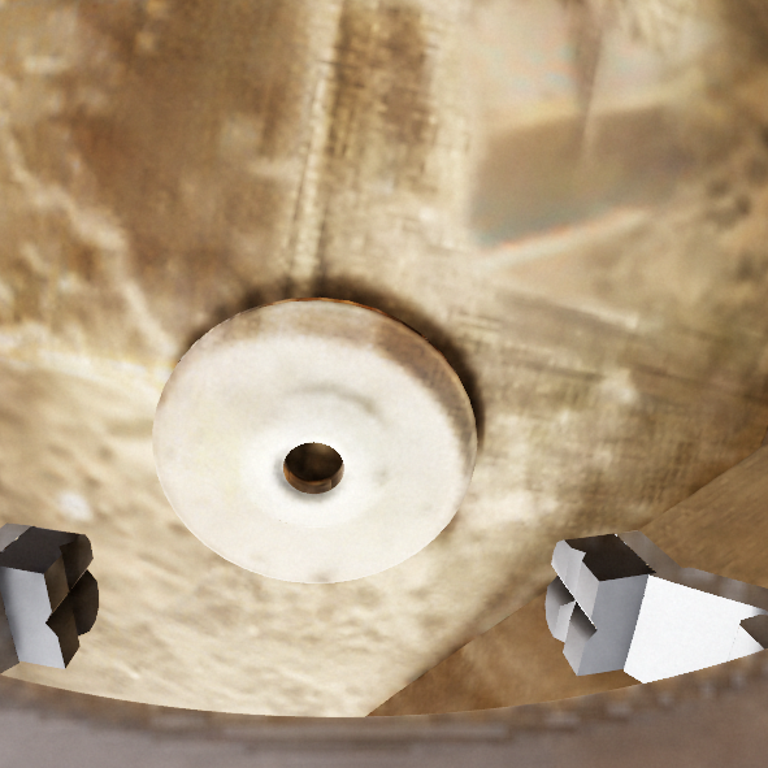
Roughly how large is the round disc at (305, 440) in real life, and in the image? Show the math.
Physical size ~ 7.0 cm
Opposite edges: (152, 440), (476, 440)
Size in pixels = 476 - 152 = 324 px
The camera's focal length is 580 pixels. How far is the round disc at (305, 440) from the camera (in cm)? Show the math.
Distance = focal length * physical size / size in pixels = 580 * 7.0 / 324 = 12.5 cm
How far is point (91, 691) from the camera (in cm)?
15.3
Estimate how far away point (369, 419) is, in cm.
11.6
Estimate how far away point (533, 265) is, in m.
0.113
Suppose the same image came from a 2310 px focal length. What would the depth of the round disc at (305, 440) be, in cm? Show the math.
Distance = focal length * physical size / size in pixels = 2310 * 7.0 / 324 = 49.9 cm
